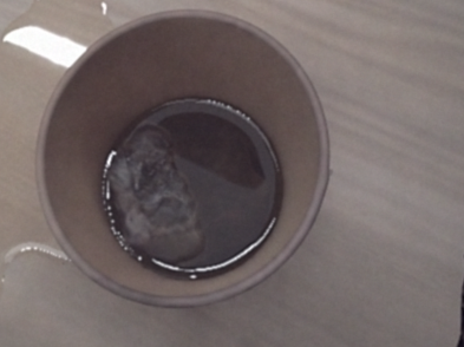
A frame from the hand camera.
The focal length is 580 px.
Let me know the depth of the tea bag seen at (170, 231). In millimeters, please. 185 mm
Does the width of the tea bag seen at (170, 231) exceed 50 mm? no
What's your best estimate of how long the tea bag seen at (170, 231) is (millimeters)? 44 mm
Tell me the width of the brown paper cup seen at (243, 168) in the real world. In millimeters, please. 72 mm
